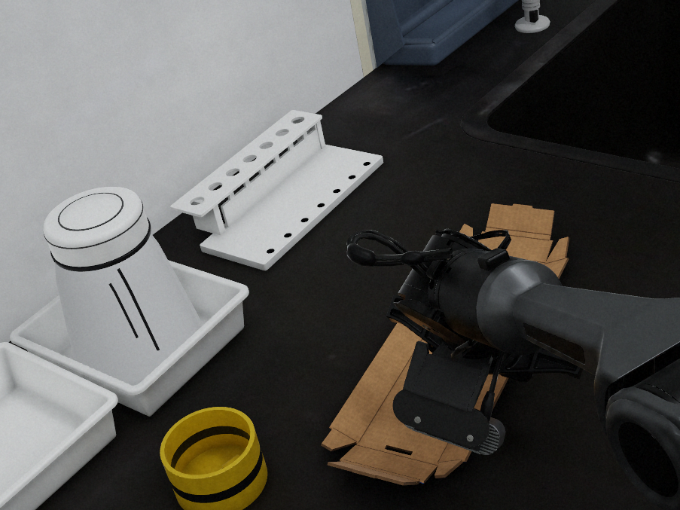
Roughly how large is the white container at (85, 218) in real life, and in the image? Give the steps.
Physical size ≈ 9.3 cm
Edges: (49, 246), (144, 211)
Size in the image = √((144 - 49)² + (246 - 211)²) = 101 px
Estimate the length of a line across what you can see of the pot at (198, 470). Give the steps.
Physical size ≈ 8.0 cm
Edges: (168, 478), (260, 447)
Size in the image = √((260 - 168)² + (478 - 447)²) = 97 px
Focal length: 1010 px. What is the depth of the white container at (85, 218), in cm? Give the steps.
Depth = focal length × physical size / size in the image = 1010 × 9.3 / 101 = 93.0 cm
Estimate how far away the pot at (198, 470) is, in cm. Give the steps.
Depth = focal length × physical size / size in the image = 1010 × 8.0 / 97 = 83.3 cm
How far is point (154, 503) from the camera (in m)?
0.88
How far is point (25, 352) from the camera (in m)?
1.00
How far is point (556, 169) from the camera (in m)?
1.18
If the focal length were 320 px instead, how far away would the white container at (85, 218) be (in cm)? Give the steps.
Depth = focal length × physical size / size in the image = 320 × 9.3 / 101 = 29.5 cm
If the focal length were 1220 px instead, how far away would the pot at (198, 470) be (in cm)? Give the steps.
Depth = focal length × physical size / size in the image = 1220 × 8.0 / 97 = 100.6 cm
